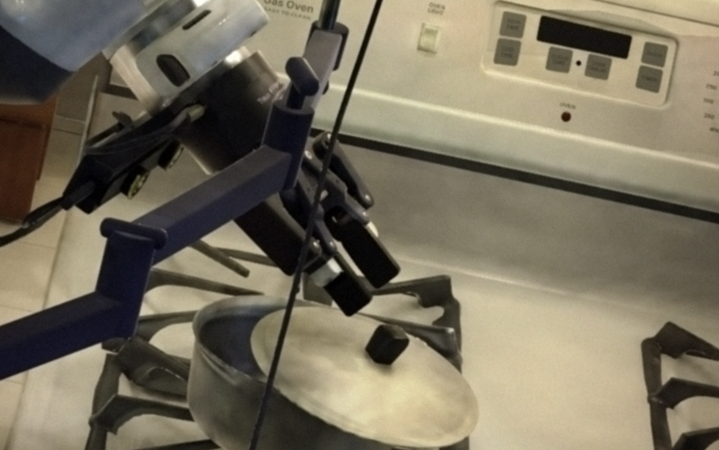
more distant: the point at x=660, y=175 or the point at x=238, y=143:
point at x=660, y=175
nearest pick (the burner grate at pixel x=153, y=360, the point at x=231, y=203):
point at x=231, y=203
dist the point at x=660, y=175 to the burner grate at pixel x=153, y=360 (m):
0.46
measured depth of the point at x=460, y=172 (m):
2.67
